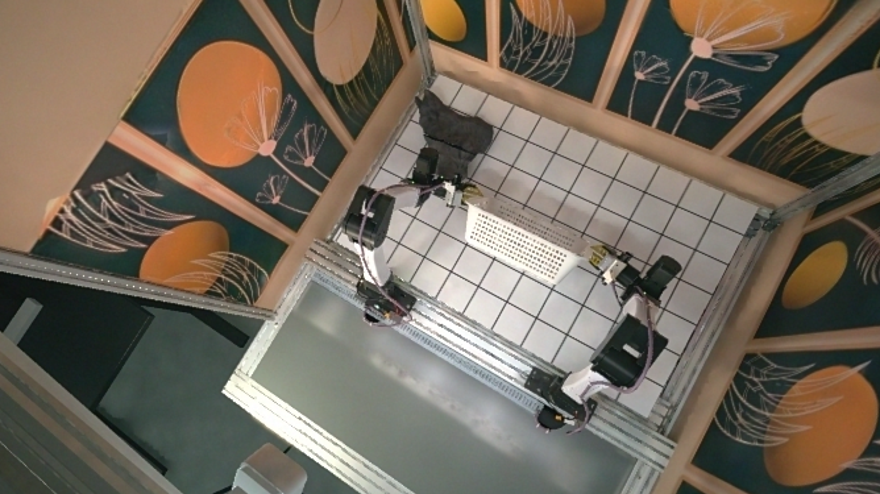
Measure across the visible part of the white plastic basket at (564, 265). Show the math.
Actual size ≈ 30.5 cm
Edge pixels: (467, 212), (575, 266)
Size in pixels = √((575 − 467)² + (266 − 212)²) = 121 px
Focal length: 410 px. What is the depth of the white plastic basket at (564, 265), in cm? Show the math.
Distance from the camera = focal length × actual size / size in pixels = 410 × 30.5 / 121 = 103.3 cm
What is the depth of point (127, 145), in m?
0.718
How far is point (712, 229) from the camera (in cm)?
119.1
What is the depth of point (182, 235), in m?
0.913
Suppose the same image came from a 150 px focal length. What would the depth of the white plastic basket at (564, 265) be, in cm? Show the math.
Distance from the camera = focal length × actual size / size in pixels = 150 × 30.5 / 121 = 37.8 cm
